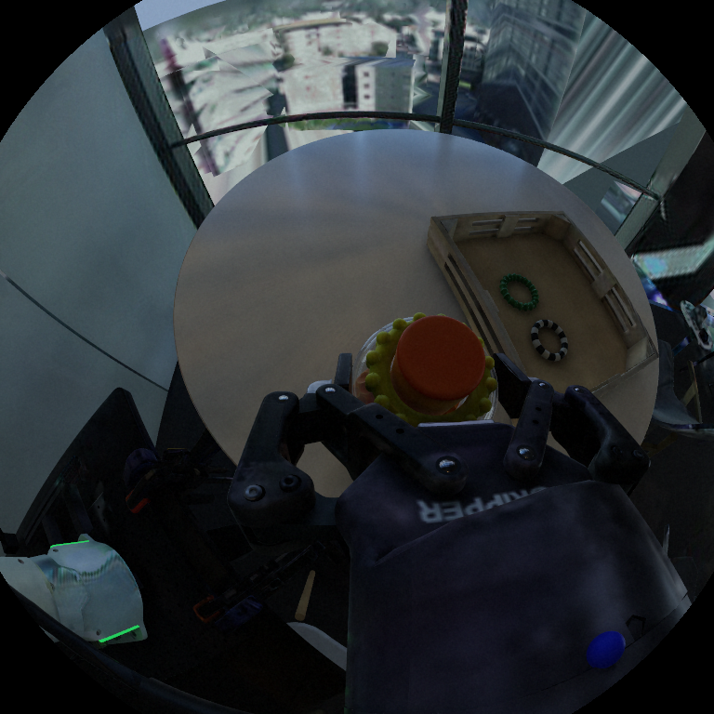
<question>Distance from point (123, 492) to point (414, 505), in cm?</question>
<answer>47.1 centimetres.</answer>
<question>For the log: distance between point (235, 505) and the green ring at (507, 278), in cm?</question>
<answer>41.3 centimetres.</answer>
<question>Estimate the true distance between point (397, 332) and the wooden tray at (482, 303). Use cm.</question>
<answer>20.3 centimetres.</answer>
<question>need distance point (653, 399) to point (154, 579)
Use cm.</question>
<answer>81.0 centimetres.</answer>
<question>Give me the range from the camera to the green ring at (507, 278). Use cm.</question>
<answer>36.0 centimetres.</answer>
<question>Pick the farther one: point (154, 579) or point (653, 399).</question>
<answer>Point (653, 399).</answer>
<question>How far does the wooden tray at (482, 303) lie from the point of view of this shot, in cm?</question>
<answer>29.9 centimetres.</answer>
